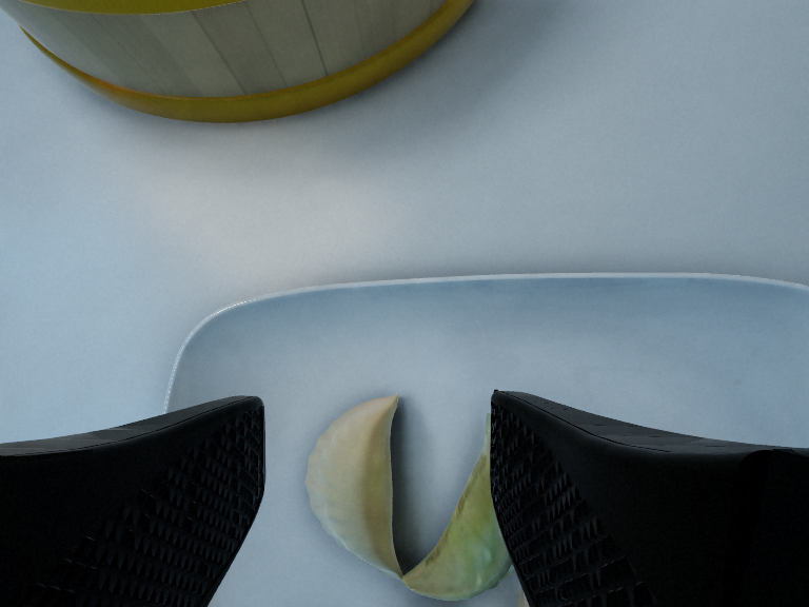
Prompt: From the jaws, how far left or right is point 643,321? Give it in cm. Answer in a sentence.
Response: The left/right gap between the gripper fingers and point 643,321 measures 9.1 cm right.

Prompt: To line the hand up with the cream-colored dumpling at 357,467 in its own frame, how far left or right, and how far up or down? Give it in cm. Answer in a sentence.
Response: The sideways and vertical offset from the gripper's axis to the cream-colored dumpling at 357,467 is 0.8 cm left and 2.4 cm down.

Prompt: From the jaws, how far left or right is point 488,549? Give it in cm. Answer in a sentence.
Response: The left/right gap between the gripper fingers and point 488,549 measures 3.1 cm right.

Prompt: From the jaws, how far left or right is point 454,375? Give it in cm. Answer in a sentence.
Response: The left/right gap between the gripper fingers and point 454,375 measures 2.5 cm right.

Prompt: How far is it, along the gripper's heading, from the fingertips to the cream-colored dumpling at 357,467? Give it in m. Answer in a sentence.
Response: The cream-colored dumpling at 357,467 lies ahead of the gripper tips, along the gripper axis, by 0.034 m.

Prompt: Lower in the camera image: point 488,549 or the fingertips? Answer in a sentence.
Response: Point 488,549 is lower in the camera image.

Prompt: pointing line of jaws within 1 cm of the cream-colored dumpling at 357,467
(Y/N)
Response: N.

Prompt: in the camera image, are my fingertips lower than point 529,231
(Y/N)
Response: Y.

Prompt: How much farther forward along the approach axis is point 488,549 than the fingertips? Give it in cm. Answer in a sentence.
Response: Measured along the approach axis, the fingertips are short of point 488,549 by 2.6 cm.

